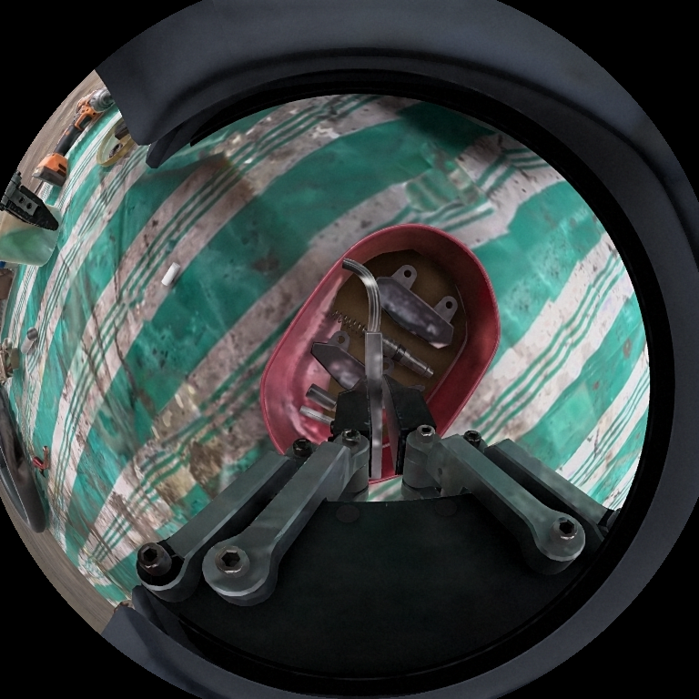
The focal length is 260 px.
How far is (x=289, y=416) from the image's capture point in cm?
20.2

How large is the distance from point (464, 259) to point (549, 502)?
0.549ft

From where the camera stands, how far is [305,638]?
2.0 cm

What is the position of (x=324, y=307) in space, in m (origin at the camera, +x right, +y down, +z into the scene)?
(-0.019, -0.032, 0.194)

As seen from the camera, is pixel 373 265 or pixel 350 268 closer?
pixel 350 268

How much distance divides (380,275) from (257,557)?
0.189 meters

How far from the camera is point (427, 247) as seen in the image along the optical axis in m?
0.182

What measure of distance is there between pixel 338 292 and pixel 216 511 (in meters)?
0.174

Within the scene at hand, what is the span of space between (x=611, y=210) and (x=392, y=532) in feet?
0.172

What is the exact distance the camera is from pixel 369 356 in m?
0.132

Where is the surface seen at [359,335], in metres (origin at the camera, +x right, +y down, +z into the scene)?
(0.007, -0.011, 0.196)

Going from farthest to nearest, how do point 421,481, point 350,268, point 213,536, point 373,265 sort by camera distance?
point 373,265
point 350,268
point 421,481
point 213,536

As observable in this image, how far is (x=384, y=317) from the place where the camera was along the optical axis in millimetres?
194

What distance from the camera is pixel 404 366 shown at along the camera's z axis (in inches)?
7.72

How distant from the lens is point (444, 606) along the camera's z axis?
0.023 metres

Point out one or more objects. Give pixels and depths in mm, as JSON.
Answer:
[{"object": "grey stepped metal cylinder", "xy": [395, 347], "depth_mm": 185}]

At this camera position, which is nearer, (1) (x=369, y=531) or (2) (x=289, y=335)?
(1) (x=369, y=531)

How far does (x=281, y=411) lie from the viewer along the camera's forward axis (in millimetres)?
193
